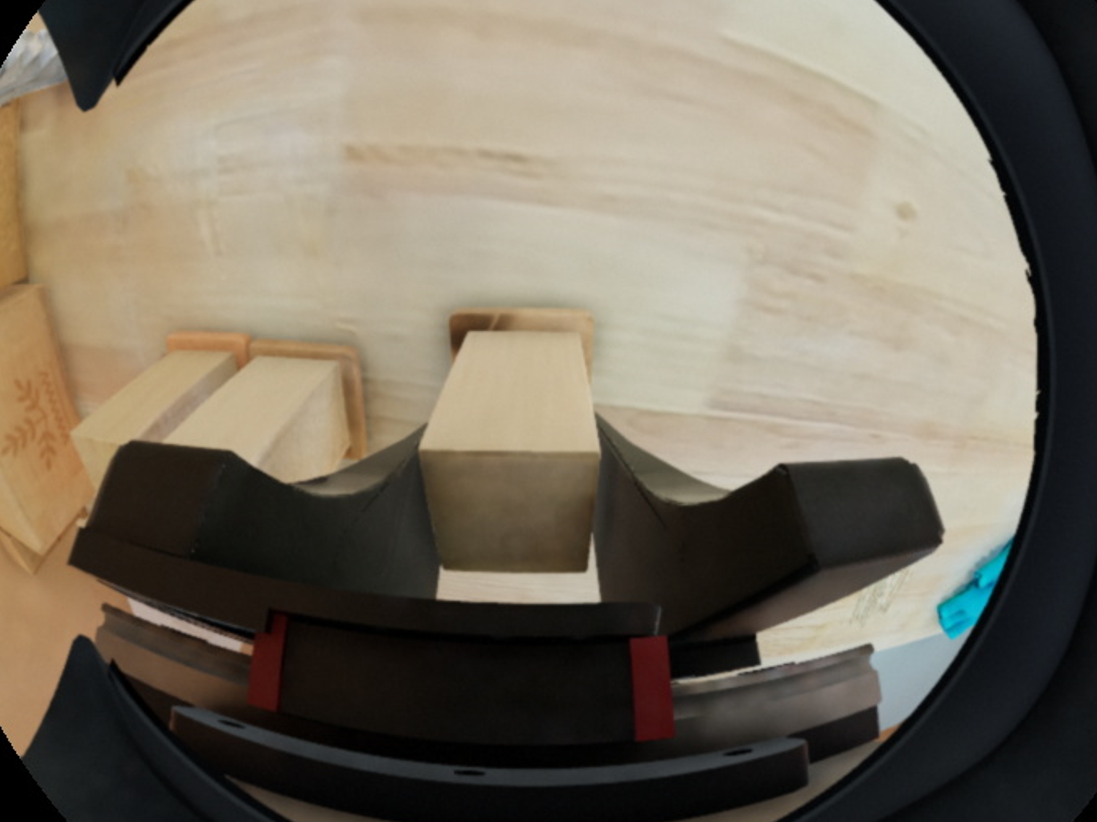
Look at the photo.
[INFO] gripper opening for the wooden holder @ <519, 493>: 42 mm
